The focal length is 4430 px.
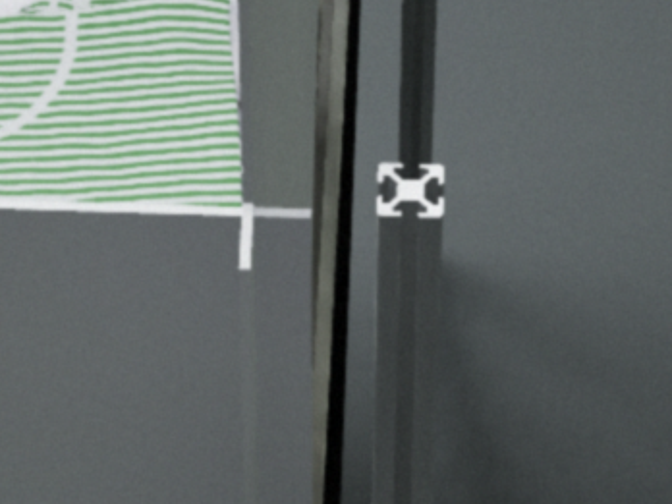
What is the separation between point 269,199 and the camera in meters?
2.217

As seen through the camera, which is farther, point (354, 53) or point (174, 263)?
point (354, 53)

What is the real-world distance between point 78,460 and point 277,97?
227 millimetres

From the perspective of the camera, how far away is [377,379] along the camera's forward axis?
2111 millimetres

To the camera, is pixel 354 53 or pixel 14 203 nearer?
pixel 14 203

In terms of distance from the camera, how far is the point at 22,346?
210.9cm

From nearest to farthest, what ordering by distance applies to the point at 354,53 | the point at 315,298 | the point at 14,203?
1. the point at 14,203
2. the point at 315,298
3. the point at 354,53

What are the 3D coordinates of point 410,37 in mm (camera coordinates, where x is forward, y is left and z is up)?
(3816, -64, 185)

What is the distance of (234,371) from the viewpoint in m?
2.120

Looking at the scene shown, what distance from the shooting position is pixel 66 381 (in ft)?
6.993

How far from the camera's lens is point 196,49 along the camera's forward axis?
10.683 ft

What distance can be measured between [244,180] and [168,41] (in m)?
1.262

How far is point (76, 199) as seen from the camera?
3175 mm

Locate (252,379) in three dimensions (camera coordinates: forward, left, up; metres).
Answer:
(2.071, 0.039, -0.060)

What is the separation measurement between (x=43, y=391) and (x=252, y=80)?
0.831 ft

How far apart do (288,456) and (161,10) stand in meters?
1.138

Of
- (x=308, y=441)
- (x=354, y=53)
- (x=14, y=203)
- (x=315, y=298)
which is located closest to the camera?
(x=14, y=203)

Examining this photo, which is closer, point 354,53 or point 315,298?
point 315,298

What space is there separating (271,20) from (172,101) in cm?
107.2

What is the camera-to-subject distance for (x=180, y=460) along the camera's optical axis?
218.3cm

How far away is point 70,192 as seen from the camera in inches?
125.16

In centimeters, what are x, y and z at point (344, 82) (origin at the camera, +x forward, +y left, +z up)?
(330.4, -0.6, 12.7)

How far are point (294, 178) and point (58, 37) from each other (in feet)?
2.223
